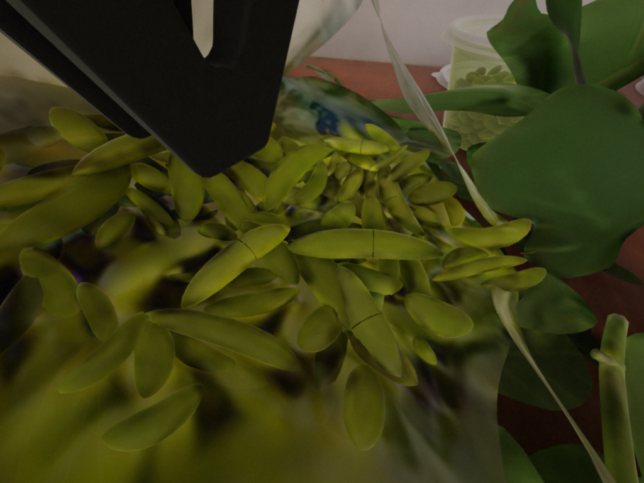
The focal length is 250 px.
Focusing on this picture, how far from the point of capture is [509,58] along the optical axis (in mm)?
122

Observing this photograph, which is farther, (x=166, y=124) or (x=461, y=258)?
(x=461, y=258)

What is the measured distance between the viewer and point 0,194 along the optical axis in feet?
0.19

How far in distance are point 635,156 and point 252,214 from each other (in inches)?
5.52

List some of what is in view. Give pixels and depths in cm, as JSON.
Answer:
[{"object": "green edamame pod", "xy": [319, 243], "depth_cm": 8.3}]

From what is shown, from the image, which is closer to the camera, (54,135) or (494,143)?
(54,135)

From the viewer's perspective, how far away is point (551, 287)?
0.09 m

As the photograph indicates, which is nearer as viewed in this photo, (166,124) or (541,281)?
(166,124)

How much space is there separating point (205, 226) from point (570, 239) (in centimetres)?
14.1

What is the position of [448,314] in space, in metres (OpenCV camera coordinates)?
(0.037, 0.021, 0.073)

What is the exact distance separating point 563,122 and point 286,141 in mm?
117

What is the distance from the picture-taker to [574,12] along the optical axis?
3.94 inches

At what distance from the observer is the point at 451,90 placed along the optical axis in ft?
0.49

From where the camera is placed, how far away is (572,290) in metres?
0.09

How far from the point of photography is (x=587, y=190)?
9.8 cm

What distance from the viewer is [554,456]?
0.255ft

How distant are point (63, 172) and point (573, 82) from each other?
0.21 m

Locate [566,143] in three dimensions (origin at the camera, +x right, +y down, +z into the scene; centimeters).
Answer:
(9.7, -3.9, 9.9)
